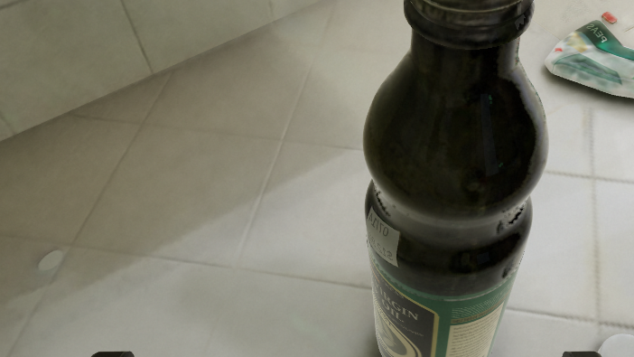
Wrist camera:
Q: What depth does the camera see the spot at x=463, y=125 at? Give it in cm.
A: Somewhere near 17.1cm.
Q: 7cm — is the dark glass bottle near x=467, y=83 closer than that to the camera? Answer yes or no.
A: no
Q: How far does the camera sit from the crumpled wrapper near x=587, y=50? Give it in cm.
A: 44.6cm, roughly.
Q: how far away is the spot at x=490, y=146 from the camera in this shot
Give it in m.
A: That's 0.173m.
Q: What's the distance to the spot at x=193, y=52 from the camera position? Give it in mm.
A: It's 513mm away.
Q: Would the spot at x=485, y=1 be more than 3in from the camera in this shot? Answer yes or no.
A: yes
